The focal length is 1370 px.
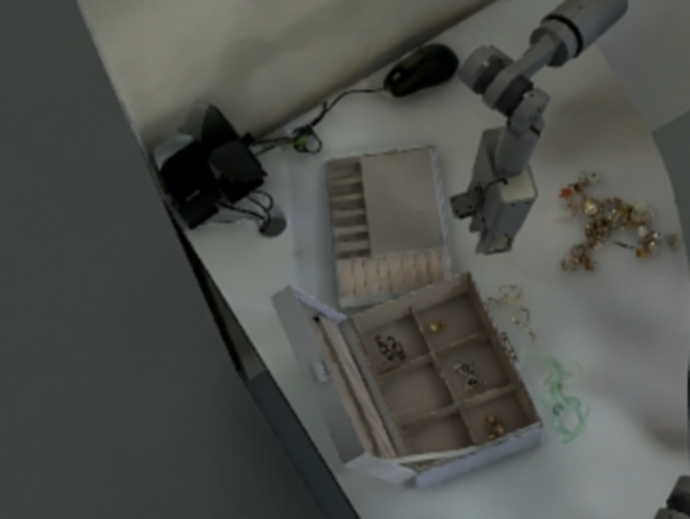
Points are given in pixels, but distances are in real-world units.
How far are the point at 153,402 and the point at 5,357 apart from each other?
0.323 m

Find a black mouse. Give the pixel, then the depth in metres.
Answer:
[421,67], 1.955 metres

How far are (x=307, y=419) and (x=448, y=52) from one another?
568mm

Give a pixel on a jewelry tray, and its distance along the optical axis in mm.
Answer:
[346,211], 1892 mm

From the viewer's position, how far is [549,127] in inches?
76.51

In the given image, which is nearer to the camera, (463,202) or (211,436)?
(463,202)

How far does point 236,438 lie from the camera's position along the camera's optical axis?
101.05 inches

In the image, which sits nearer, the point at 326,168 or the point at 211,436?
the point at 326,168

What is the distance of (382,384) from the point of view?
5.888 ft

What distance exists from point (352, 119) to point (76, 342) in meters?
0.957

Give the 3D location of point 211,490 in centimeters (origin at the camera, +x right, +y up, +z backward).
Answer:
(-24.8, -42.9, -252.8)

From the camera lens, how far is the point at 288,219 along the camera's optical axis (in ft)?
6.287

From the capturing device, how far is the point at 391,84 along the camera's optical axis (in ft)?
6.466

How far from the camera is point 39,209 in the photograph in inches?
110.69

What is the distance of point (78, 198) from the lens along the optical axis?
281.4cm

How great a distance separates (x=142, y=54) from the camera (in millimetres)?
1677

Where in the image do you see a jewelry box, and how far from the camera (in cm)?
(399,421), 177.2 cm

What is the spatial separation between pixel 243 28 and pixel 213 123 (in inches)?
5.15

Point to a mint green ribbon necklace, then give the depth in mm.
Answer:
(556, 410), 1758 mm

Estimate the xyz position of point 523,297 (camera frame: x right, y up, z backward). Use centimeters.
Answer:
(23.5, -5.0, -183.9)
